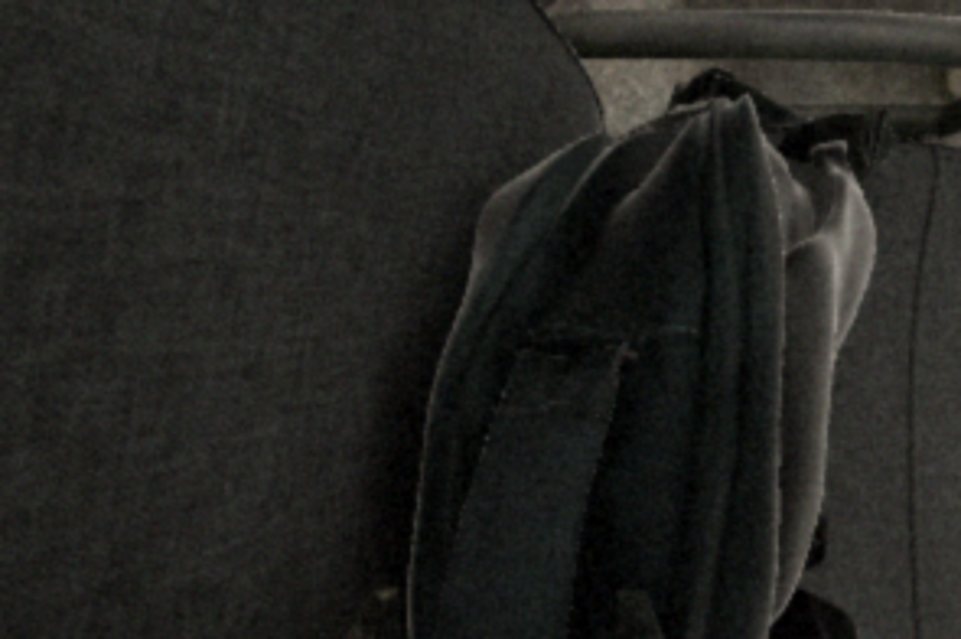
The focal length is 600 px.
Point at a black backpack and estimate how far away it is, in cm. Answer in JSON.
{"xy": [614, 330], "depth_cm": 16.6}
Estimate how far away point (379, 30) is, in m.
0.190
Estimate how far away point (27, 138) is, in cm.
10.9
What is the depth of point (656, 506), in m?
0.157
